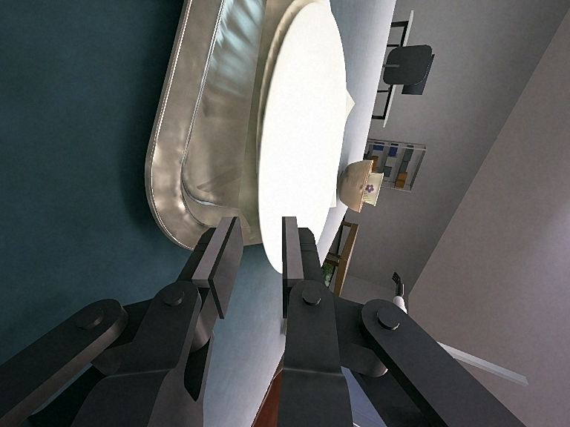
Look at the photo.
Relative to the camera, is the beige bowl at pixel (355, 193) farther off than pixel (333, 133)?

Yes.

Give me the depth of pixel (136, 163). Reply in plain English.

Close to 74 mm.

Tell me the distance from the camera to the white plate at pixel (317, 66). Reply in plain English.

That's 166 mm.

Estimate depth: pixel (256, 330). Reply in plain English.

226 mm or so.

